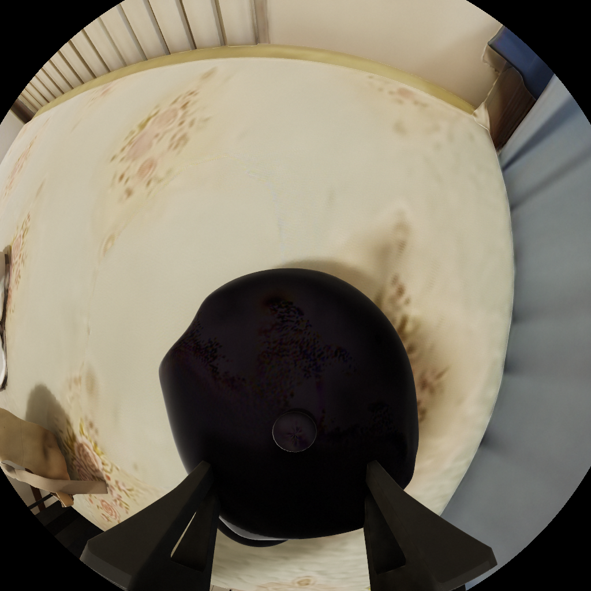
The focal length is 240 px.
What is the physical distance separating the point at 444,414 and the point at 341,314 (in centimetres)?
18.8

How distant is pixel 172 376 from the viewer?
92mm

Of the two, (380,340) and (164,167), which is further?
(164,167)

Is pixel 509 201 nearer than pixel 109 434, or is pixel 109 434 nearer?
pixel 109 434

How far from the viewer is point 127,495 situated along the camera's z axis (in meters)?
0.16

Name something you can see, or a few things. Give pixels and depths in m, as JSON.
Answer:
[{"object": "black cap", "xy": [315, 349], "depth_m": 0.090}]

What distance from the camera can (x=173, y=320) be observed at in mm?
194

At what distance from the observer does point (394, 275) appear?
20.0 cm

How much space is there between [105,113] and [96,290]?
1.191 ft

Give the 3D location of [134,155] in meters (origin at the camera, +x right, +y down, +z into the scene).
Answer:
(-0.211, -0.184, 0.219)

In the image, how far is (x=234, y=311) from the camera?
0.334 feet

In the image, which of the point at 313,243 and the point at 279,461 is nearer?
the point at 279,461

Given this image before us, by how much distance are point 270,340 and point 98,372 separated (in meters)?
0.24

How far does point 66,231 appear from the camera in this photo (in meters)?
0.21

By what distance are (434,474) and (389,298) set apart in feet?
0.68

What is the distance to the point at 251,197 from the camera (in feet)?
0.69

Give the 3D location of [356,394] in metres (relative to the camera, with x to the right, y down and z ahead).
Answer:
(0.024, 0.039, 0.086)

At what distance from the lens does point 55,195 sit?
21.6 centimetres
